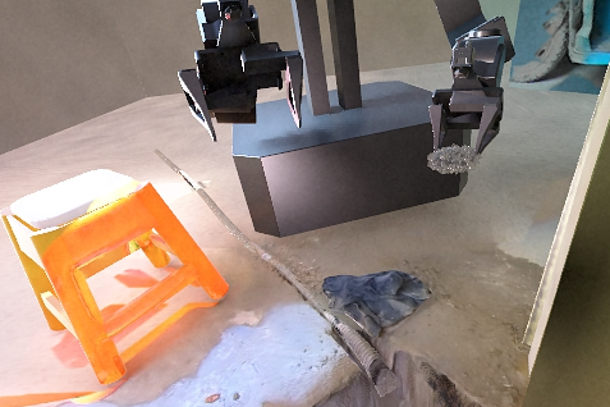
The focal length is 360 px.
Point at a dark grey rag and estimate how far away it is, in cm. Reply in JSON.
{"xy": [389, 288], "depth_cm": 69.8}
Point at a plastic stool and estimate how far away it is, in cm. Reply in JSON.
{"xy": [78, 246], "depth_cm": 56.5}
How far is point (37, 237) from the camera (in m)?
0.52
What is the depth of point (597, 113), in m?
0.38
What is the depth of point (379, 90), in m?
1.20
